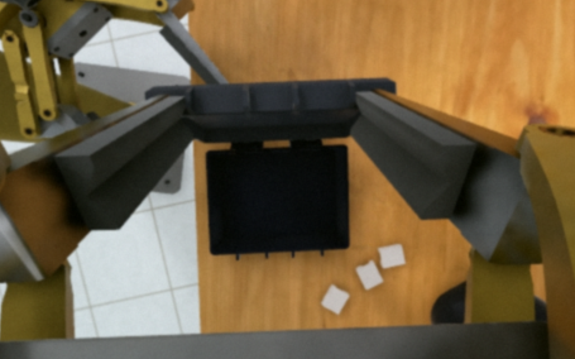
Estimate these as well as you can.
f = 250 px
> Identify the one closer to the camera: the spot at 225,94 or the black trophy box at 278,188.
spot at 225,94
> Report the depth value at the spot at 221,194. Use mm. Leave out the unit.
247
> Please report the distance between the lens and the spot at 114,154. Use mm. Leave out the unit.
61
